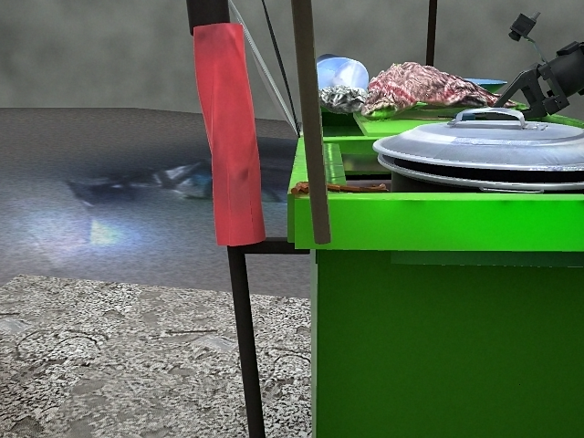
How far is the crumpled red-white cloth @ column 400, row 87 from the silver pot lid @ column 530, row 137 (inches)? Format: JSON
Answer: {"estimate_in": 17.2}
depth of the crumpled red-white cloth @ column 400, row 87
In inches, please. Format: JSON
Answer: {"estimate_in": 39.4}
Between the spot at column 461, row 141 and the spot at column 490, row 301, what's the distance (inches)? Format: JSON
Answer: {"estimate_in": 6.3}
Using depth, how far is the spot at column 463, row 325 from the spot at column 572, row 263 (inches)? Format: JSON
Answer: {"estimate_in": 4.2}
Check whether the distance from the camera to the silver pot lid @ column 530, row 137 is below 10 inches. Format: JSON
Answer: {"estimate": false}
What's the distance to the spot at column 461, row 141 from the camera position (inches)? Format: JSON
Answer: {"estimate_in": 23.4}
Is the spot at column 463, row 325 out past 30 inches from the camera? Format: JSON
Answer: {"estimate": false}
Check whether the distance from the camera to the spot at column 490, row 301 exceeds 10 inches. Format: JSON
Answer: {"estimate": true}
